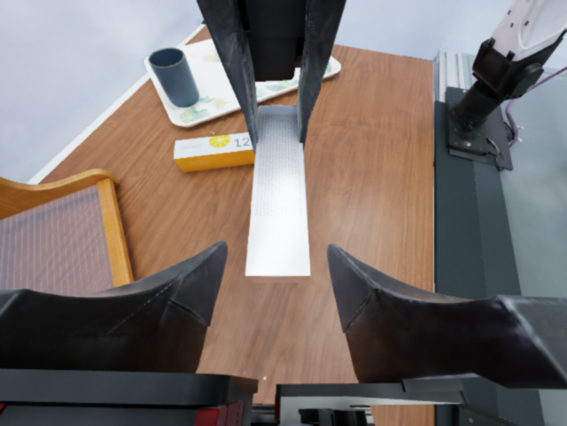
dist the dark cup @ (183, 93) to the silver toothpaste box @ (285, 169)? Tell me briefly. Answer: About 15.6 inches.
Between the silver toothpaste box @ (285, 169) and the dark cup @ (183, 93), what's closest to the camera? Tell me briefly. Answer: the silver toothpaste box
For this image, is point (272, 70) less than 16 inches away from the camera? Answer: yes
Is point (154, 158) less than 30 inches out from the lens? Answer: yes
How far is point (222, 373) from point (434, 67)? Tell me briefly. Answer: Straight line: 33.7 inches.
Seen from the camera, which is farther off, point (434, 67) or point (213, 331)? Tell me briefly. Answer: point (434, 67)
